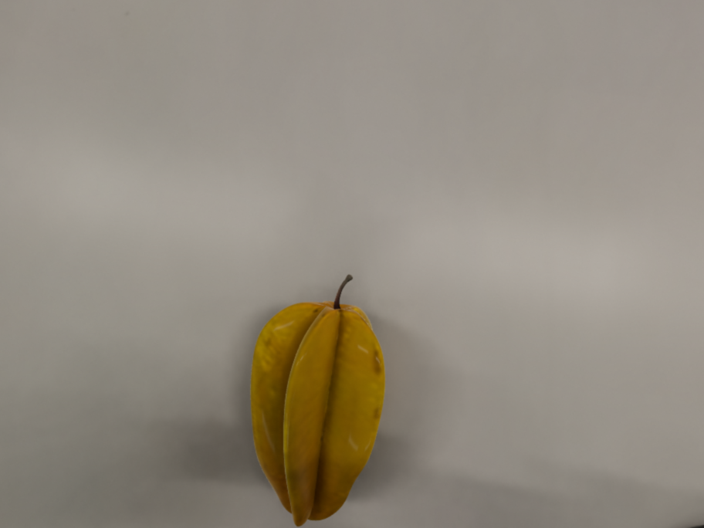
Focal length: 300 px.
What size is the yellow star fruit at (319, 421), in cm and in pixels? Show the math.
Actual size: about 12.3 cm
Endpoints: (313, 301), (325, 518)
Size in pixels = sqrt((325 - 313)^2 + (518 - 301)^2) = 217 px
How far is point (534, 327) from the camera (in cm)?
21.2
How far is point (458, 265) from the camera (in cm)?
21.4
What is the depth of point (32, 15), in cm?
22.4
